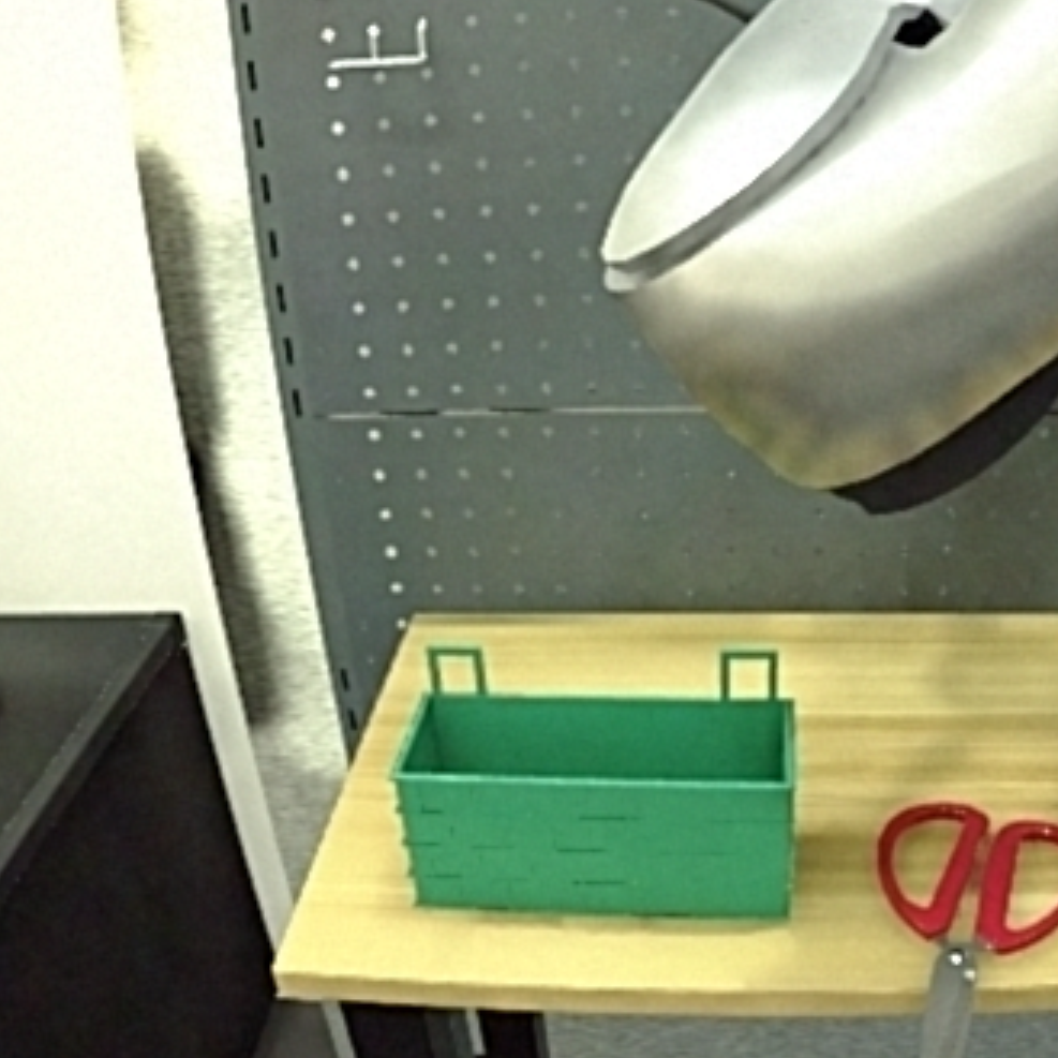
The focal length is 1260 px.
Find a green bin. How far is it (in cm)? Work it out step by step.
Pixel: (602, 799)
Edges: (389, 778), (797, 786)
Size in the image = √((797 - 389)² + (786 - 778)²) = 408 px
Actual size ≈ 15.9 cm
Distance = focal length × actual size / size in the image = 1260 × 15.9 / 408 = 49.1 cm
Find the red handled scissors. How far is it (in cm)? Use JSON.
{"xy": [998, 937], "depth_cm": 48.3}
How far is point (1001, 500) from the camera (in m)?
0.68
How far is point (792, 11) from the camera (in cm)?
21.2
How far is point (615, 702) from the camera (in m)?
0.53
